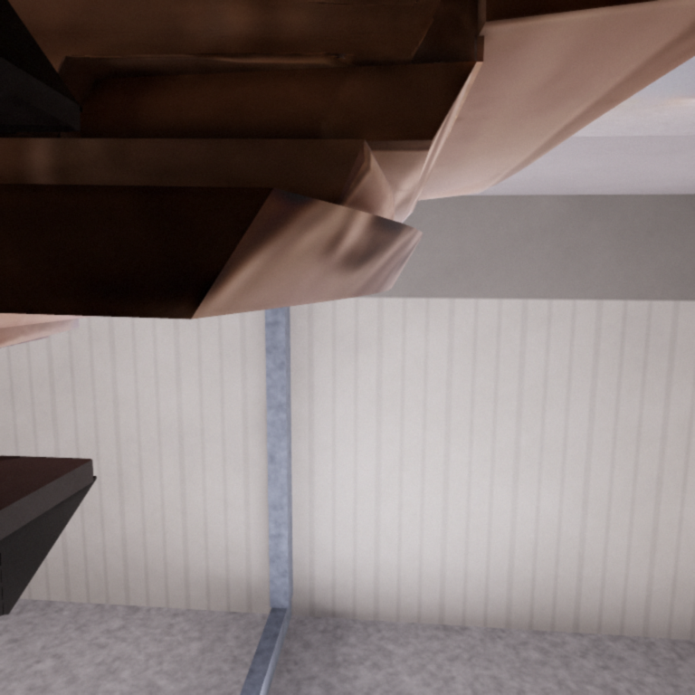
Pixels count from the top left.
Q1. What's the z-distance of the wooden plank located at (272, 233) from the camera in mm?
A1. 88 mm

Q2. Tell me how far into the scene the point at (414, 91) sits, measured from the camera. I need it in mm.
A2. 162 mm

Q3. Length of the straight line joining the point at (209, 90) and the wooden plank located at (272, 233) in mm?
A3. 109 mm

